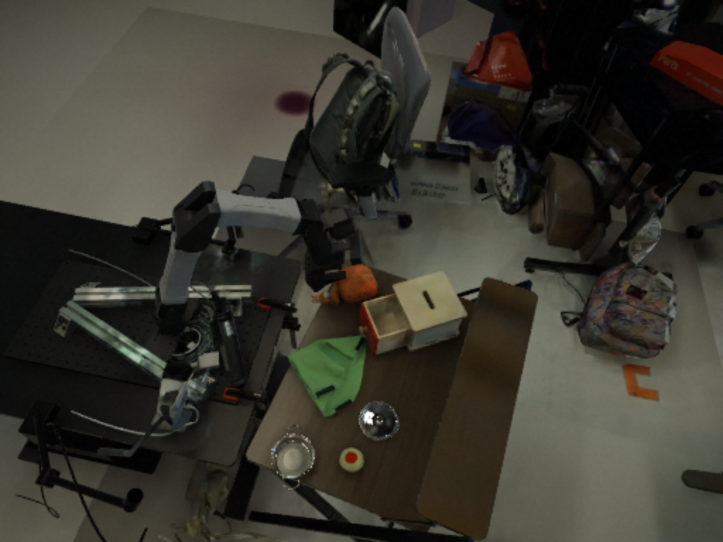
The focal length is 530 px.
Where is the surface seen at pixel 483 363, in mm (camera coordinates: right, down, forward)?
(290, 220, 1261)

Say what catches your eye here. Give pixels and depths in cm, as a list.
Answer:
- green cloth [324, 369]: 135.4 cm
- wooden box [425, 308]: 136.2 cm
- rucksack [359, 102]: 181.5 cm
- silver pot lid [377, 424]: 128.7 cm

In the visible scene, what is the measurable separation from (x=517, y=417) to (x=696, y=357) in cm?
87.8

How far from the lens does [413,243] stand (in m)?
2.555

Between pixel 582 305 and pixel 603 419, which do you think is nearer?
pixel 603 419

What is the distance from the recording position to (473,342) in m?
1.292

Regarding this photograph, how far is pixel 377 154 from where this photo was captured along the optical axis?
1.983 meters

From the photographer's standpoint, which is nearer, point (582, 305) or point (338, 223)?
point (338, 223)

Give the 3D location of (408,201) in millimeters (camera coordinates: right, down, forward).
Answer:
(242, -358, 2719)

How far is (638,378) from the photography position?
2.200 metres

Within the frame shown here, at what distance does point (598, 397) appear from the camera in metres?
2.141

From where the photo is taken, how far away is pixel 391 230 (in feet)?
8.512

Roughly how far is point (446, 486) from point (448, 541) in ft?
0.342

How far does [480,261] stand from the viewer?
2.514 meters

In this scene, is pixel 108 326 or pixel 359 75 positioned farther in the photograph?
pixel 359 75

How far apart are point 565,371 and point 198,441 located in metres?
1.556

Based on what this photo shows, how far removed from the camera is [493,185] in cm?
282.4

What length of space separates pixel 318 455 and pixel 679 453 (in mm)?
1552
